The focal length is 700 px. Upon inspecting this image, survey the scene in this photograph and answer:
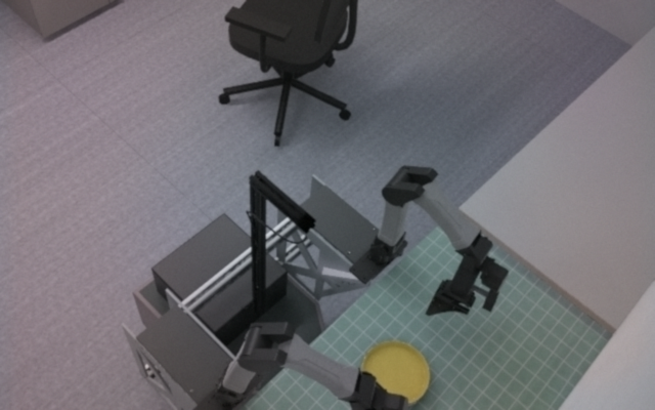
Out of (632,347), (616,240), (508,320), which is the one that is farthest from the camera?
(616,240)

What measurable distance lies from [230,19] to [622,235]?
163.5cm

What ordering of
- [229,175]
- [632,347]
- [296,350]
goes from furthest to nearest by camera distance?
[229,175]
[296,350]
[632,347]

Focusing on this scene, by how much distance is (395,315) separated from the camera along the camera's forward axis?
201.0 centimetres

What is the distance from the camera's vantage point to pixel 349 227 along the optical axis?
7.075 ft

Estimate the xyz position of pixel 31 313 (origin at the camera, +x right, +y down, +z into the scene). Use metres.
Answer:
(-1.156, 0.421, 2.728)

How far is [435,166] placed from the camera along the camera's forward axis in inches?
128.76

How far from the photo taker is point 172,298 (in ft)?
6.564

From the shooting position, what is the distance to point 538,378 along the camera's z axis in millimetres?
1925

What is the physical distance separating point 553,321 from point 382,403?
2.341ft

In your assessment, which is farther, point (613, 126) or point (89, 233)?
point (89, 233)

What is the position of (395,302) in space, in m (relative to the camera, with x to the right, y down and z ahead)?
(0.198, 0.284, 2.031)

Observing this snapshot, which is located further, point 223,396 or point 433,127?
point 433,127

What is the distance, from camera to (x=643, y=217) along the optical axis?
226.4 cm

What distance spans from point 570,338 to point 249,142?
179.3cm

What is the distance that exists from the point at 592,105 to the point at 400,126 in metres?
1.051

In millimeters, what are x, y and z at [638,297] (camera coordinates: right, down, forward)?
(930, 277, 2094)

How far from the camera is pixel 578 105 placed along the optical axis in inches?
99.71

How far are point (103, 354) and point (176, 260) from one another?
627 mm

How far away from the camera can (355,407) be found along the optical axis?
1.550 metres

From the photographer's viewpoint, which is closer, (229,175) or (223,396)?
(223,396)

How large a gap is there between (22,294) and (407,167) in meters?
1.782

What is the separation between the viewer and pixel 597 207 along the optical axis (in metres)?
2.276
